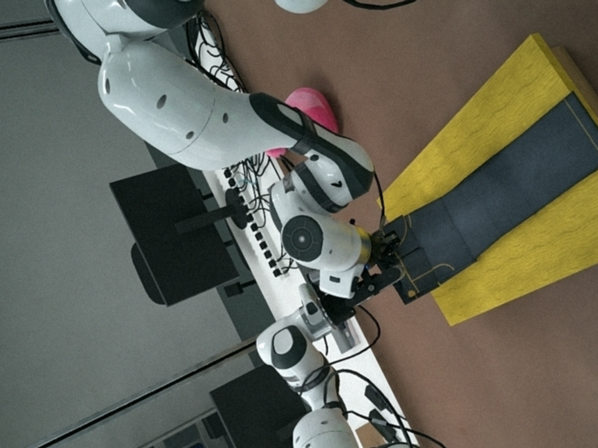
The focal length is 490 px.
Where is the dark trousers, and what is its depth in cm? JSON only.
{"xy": [557, 152], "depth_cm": 78.0}
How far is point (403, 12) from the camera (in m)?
1.05
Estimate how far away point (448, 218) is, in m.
1.02
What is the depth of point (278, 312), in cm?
235.7
